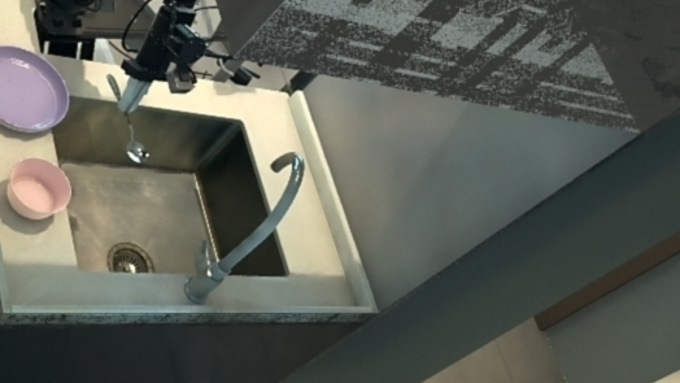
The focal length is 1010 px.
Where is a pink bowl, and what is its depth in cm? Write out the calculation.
Location: (40, 188)
Edges: (7, 188), (71, 188)
Size in pixels = 71 - 7 = 64 px
Actual size ≈ 12.2 cm
Depth = focal length · actual size / size in pixels = 1010 · 12.2 / 64 = 192.5 cm
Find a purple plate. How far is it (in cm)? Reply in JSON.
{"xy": [26, 83], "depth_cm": 199.4}
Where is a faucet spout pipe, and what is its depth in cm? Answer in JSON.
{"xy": [291, 194], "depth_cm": 176.9}
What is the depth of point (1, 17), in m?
2.065
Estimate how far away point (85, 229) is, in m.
2.146
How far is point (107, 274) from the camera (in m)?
1.846
